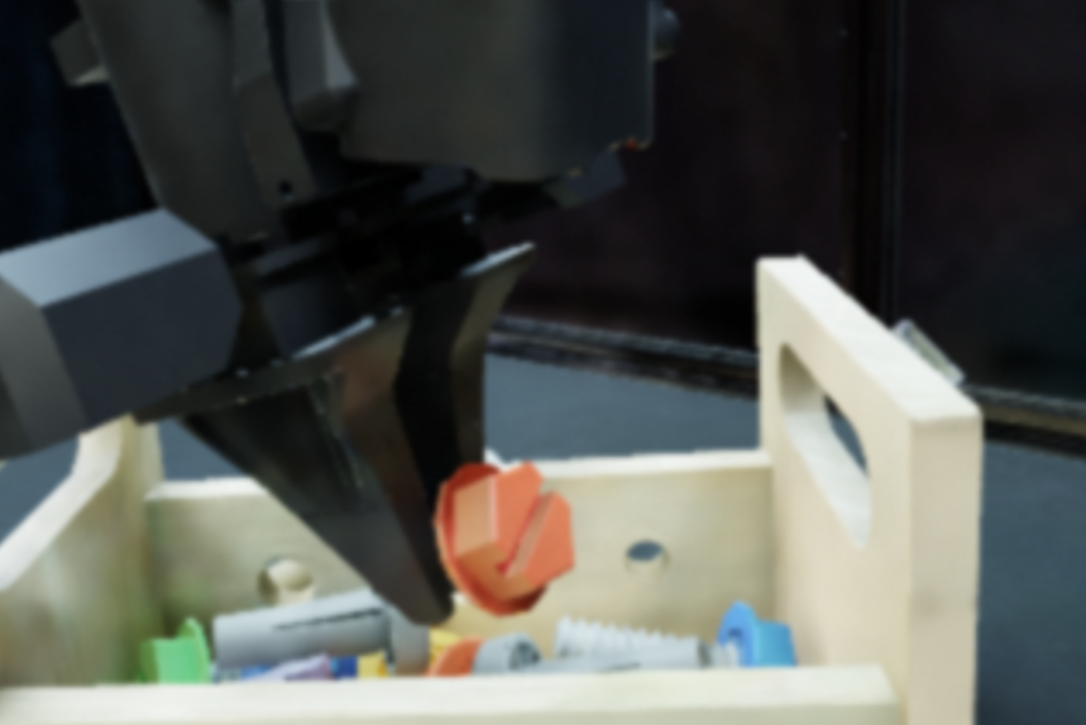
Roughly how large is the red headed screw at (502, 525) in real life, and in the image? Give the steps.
Actual size: about 3.3 cm
Edges: (496, 463), (512, 614)
Apparent size = sqrt((512 - 496)^2 + (614 - 463)^2) = 152 px
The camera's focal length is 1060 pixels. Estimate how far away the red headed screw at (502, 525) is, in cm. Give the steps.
Distance from the camera = focal length * actual size / apparent size = 1060 * 3.3 / 152 = 23.0 cm
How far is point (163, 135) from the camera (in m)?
0.207
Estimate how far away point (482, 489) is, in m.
0.218
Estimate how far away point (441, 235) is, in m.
0.251
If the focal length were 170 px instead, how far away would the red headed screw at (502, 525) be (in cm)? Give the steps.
Distance from the camera = focal length * actual size / apparent size = 170 * 3.3 / 152 = 3.7 cm
